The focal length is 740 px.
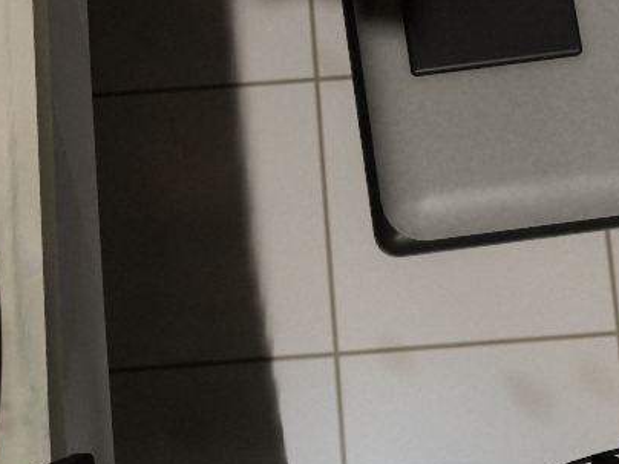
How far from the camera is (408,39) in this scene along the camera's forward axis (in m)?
0.637

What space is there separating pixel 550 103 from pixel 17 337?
20.61 inches

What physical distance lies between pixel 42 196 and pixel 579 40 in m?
0.533

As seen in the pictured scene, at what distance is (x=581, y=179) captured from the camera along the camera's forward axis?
24.51 inches

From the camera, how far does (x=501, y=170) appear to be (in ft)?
2.053

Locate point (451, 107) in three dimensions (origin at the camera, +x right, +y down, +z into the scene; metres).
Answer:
(0.123, -0.107, 0.634)

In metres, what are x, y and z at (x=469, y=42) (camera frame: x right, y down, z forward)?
(0.138, -0.164, 0.632)

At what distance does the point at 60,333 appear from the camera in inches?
9.12

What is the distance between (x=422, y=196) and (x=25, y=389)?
45.4 centimetres

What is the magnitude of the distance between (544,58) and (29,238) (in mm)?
521

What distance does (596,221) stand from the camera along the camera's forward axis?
0.708 m

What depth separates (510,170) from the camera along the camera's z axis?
625 millimetres

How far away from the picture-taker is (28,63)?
22.7cm

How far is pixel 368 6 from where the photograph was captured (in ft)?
2.172

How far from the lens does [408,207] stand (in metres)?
0.635

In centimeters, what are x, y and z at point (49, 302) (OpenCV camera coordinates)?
(-7.7, 2.1, 22.5)

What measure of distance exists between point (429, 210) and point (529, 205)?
0.284 feet
